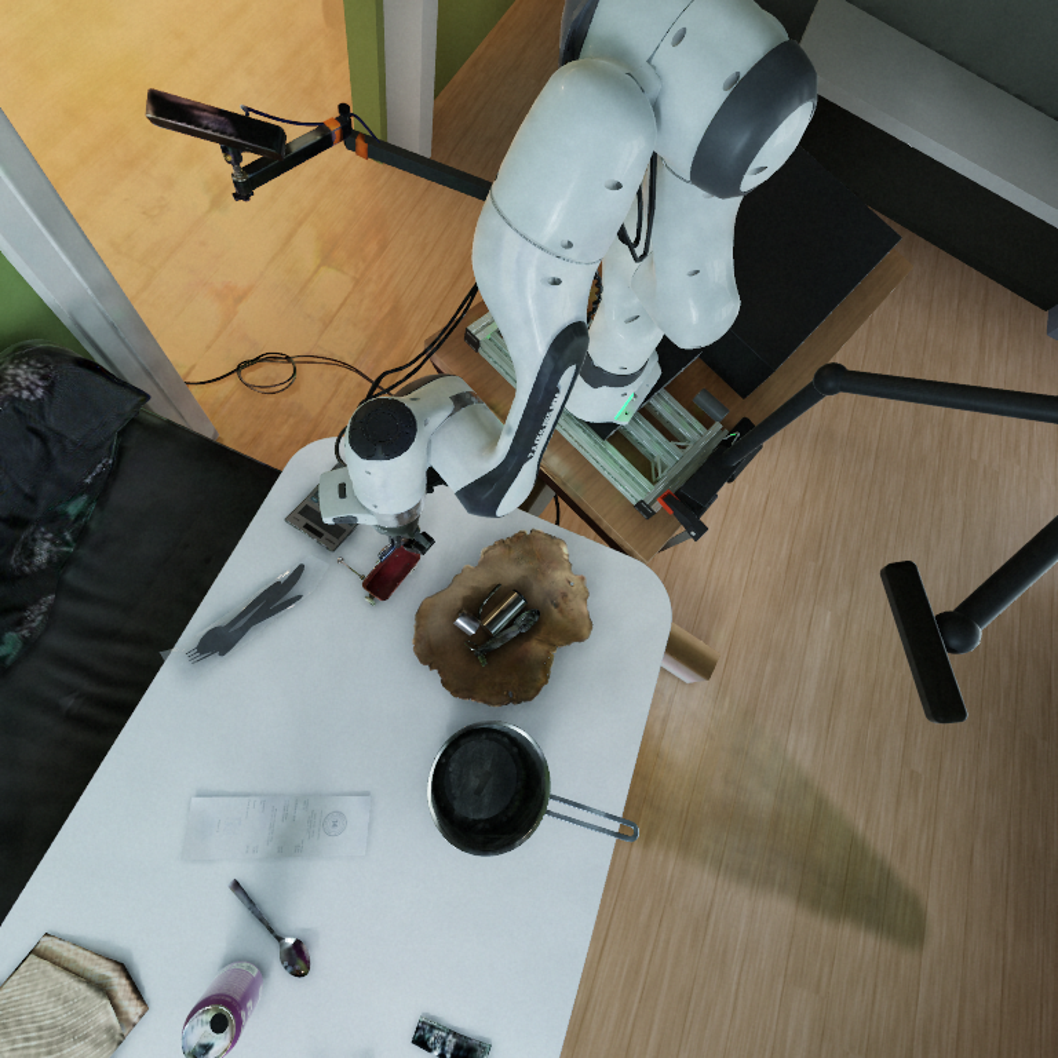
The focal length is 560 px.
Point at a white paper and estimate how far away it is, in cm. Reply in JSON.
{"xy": [270, 835], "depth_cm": 80.6}
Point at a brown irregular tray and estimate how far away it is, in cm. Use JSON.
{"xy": [438, 637], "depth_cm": 91.7}
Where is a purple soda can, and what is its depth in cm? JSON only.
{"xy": [225, 1020], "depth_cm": 64.4}
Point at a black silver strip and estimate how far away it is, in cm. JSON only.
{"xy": [442, 1043], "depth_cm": 77.0}
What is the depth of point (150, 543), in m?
1.09
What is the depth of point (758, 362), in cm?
113.8
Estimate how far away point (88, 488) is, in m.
1.07
